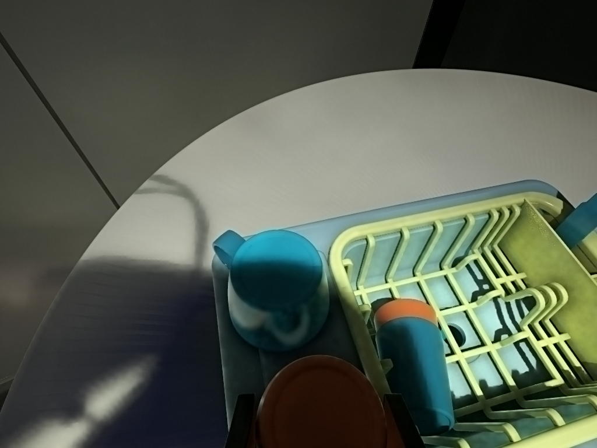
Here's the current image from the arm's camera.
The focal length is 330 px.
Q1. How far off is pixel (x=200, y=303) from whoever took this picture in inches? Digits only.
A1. 11.7

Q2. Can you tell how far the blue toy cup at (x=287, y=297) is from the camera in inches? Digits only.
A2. 5.9

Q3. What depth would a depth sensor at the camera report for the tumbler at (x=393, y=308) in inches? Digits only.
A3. 8.4

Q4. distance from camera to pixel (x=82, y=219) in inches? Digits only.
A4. 33.4

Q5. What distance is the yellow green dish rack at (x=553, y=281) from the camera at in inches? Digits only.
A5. 8.8

